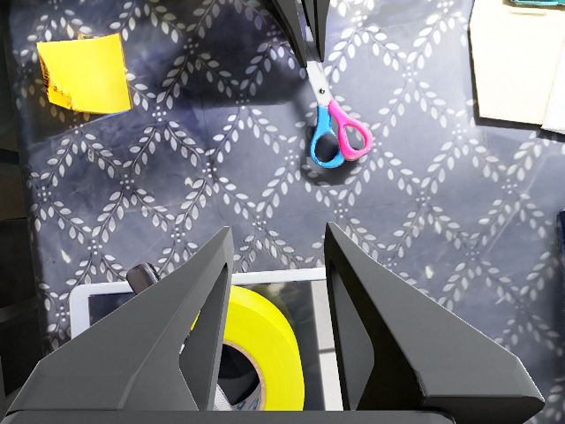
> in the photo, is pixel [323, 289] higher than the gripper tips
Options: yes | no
no
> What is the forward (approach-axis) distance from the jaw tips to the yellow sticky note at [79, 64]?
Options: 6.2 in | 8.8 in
8.8 in
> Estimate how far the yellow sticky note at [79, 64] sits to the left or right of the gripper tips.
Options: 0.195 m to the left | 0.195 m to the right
0.195 m to the left
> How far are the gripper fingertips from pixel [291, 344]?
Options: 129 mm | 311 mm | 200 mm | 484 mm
129 mm
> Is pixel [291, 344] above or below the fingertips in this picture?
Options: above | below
below
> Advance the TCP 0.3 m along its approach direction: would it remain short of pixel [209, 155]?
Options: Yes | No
No
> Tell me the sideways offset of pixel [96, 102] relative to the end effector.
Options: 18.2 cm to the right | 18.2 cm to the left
18.2 cm to the left
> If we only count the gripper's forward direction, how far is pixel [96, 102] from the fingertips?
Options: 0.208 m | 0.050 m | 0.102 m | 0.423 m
0.208 m
